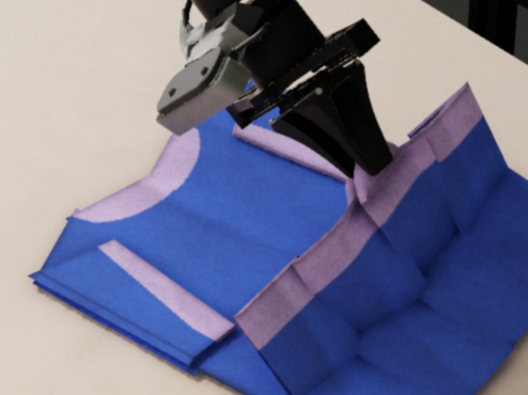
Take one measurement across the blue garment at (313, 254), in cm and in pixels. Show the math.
Real span ≈ 25.1 cm
Endpoints: (211, 377), (440, 105)
Span in the image = √((440 - 211)² + (377 - 105)²) = 356 px
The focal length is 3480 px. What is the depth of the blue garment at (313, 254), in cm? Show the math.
Depth = focal length × real span / span in the image = 3480 × 25.1 / 356 = 245.4 cm
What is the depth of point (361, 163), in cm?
234.3
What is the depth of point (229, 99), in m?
2.26
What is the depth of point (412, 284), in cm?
238.2
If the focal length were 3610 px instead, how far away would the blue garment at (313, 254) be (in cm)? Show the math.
Depth = focal length × real span / span in the image = 3610 × 25.1 / 356 = 254.5 cm
